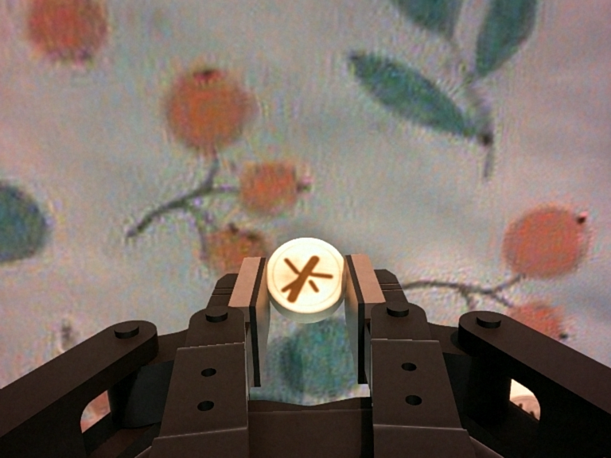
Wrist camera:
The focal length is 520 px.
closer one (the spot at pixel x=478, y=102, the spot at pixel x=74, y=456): spot at pixel x=74, y=456
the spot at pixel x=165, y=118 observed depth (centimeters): 16.7
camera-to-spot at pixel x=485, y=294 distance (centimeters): 18.7
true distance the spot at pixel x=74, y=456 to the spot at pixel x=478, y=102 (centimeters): 14.4
